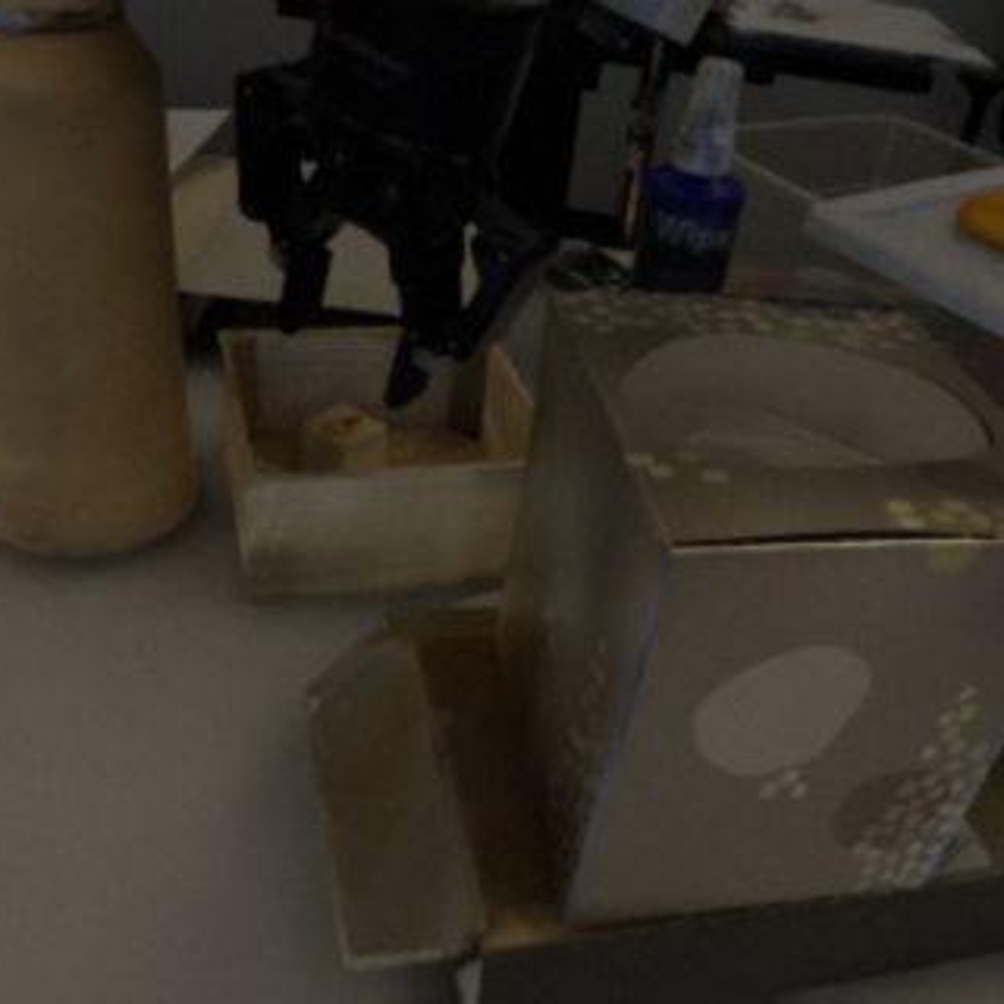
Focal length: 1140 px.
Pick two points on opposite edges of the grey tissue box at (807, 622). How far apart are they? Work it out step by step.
Actual size ≈ 16.6 cm
Edge pixels: (792, 899), (825, 301)
Size in the image = √((825 − 792)² + (899 − 301)²) = 599 px
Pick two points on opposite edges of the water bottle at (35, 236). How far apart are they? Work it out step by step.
Actual size ≈ 20.7 cm
Edge pixels: (18, 12), (60, 558)
Size in the image = √((60 − 18)² + (558 − 12)²) = 548 px
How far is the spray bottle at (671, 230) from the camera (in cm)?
57.6
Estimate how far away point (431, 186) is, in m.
0.412
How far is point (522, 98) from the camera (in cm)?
93.8
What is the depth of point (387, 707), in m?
0.359
